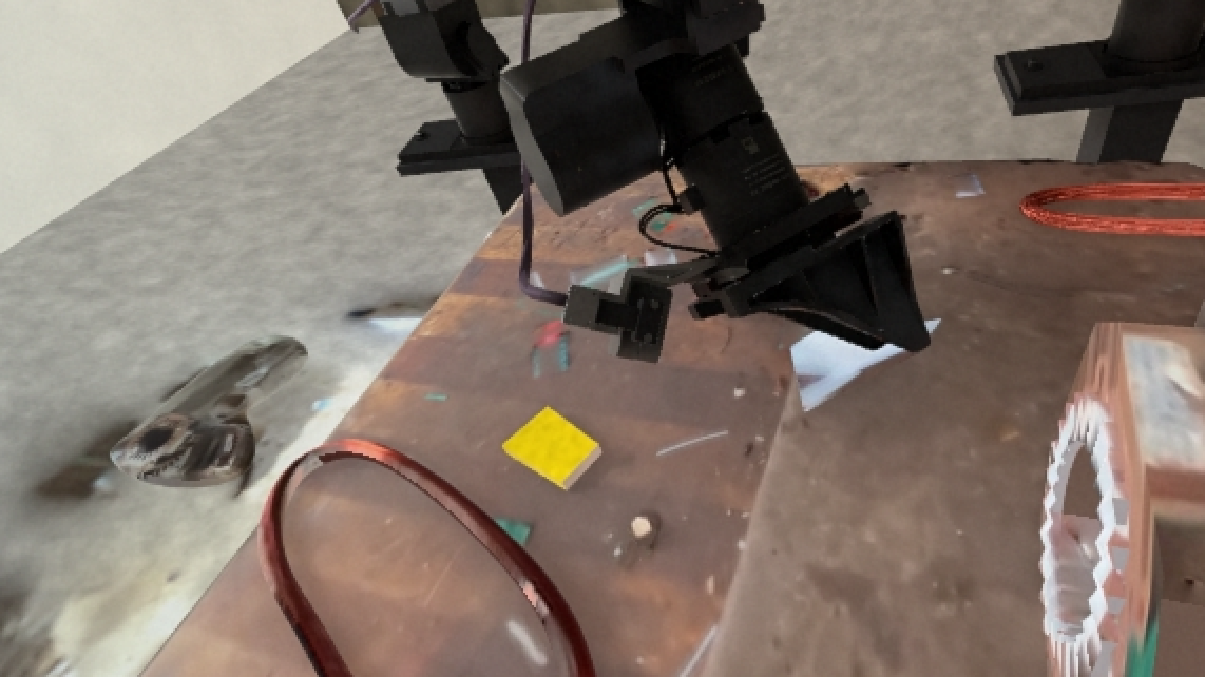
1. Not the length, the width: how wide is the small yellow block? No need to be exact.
4 centimetres
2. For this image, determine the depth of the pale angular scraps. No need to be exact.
40 centimetres
